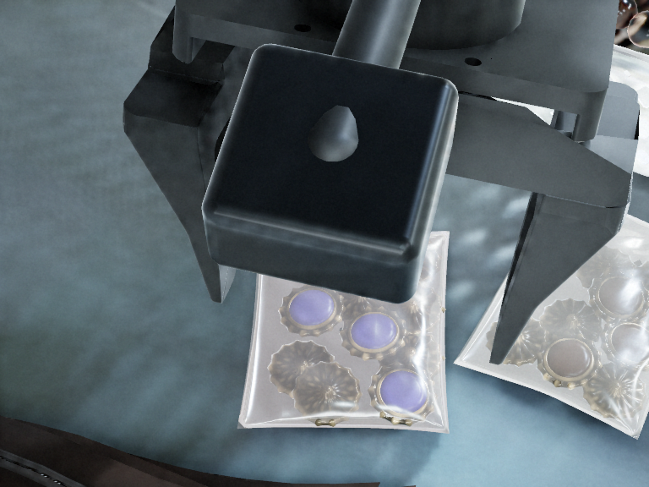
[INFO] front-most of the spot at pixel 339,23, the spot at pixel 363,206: spot at pixel 363,206
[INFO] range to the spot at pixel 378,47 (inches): 11.4
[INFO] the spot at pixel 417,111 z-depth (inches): 10.8
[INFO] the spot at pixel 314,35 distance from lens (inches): 13.0
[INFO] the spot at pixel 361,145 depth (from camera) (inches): 10.7
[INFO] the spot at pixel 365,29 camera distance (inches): 11.5
